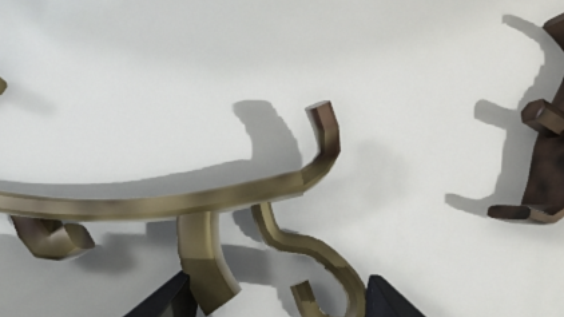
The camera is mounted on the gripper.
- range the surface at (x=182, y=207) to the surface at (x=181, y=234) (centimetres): 0.8
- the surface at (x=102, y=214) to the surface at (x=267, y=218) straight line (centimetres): 4.5
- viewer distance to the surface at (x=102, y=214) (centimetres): 10.1
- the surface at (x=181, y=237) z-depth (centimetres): 10.3
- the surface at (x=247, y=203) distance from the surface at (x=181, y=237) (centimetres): 2.0
